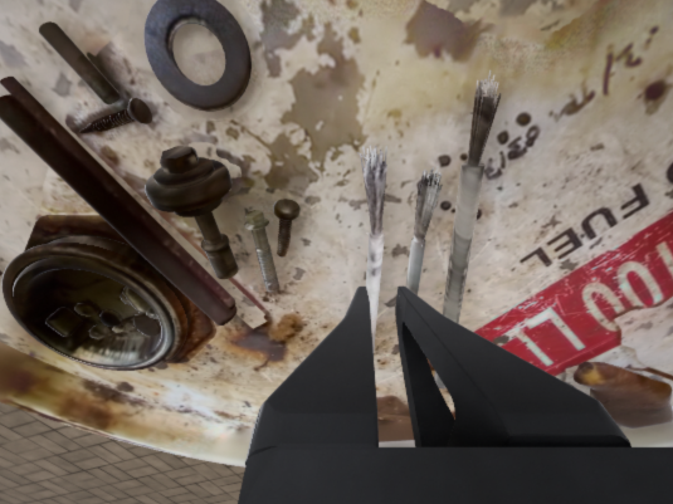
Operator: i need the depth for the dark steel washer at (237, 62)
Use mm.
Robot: The depth of the dark steel washer at (237, 62) is 90 mm.
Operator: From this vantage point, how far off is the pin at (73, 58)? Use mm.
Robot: The pin at (73, 58) sits 88 mm from the camera.
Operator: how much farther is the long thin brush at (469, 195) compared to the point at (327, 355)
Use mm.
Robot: Seen from the camera, the long thin brush at (469, 195) lies further off than the point at (327, 355) by about 39 mm.
